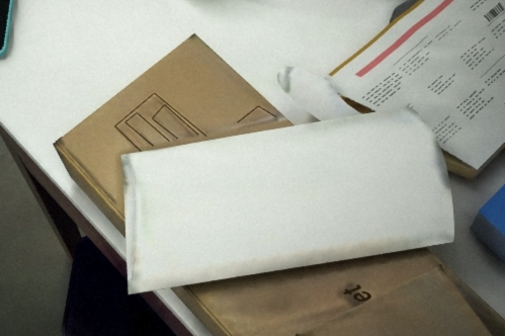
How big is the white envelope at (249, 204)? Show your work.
Actual size ≈ 28.9 cm
Edges: (125, 225), (447, 171)
Size in the image = √((447 - 125)² + (225 - 171)²) = 326 px
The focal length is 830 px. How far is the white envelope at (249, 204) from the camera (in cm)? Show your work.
Depth = focal length × actual size / size in the image = 830 × 28.9 / 326 = 73.6 cm
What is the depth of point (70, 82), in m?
0.925
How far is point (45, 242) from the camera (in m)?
1.660
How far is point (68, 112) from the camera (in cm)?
91.0
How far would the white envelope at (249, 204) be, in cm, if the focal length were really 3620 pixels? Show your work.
Depth = focal length × actual size / size in the image = 3620 × 28.9 / 326 = 320.9 cm
